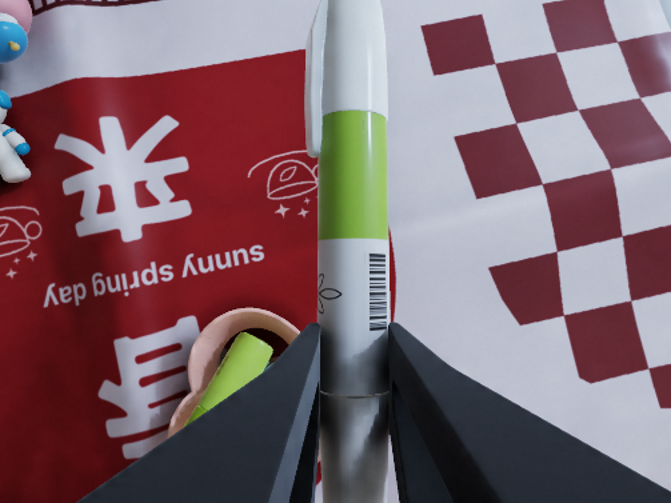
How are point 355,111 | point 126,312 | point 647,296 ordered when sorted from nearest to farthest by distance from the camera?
point 355,111
point 126,312
point 647,296

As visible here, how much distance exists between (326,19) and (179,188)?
12.0cm

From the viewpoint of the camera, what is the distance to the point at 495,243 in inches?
8.18

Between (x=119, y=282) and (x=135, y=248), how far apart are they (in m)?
0.015

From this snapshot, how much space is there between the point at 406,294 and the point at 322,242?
0.102 meters

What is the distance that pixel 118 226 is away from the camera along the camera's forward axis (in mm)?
198

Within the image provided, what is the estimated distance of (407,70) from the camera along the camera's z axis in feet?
0.709

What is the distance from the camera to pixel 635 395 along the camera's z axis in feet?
0.726

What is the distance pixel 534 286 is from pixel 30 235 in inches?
8.90

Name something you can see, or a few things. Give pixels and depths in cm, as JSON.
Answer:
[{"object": "marker cap", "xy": [346, 58], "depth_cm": 11.3}]

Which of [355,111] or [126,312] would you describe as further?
[126,312]

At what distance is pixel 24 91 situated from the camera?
204 mm

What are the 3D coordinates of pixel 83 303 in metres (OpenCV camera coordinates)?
(-0.108, 0.021, 0.201)

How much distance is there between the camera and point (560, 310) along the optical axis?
0.706ft

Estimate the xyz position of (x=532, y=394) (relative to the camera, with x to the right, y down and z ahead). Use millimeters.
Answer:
(89, 63, 217)

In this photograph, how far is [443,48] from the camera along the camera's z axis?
0.712ft

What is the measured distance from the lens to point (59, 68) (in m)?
0.199

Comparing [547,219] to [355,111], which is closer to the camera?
[355,111]
